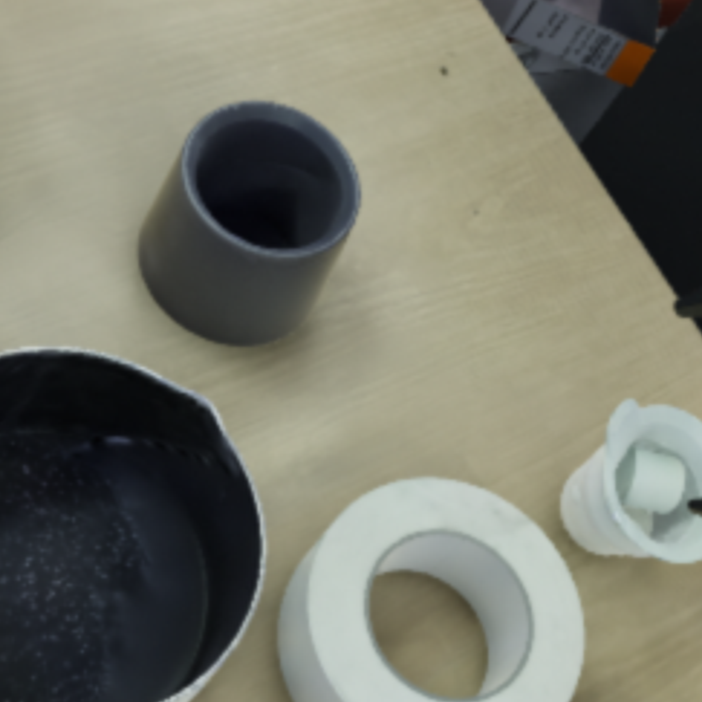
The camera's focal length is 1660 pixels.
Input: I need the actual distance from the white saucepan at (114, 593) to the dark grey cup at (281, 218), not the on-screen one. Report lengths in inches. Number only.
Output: 8.6
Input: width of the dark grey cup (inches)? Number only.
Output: 3.5
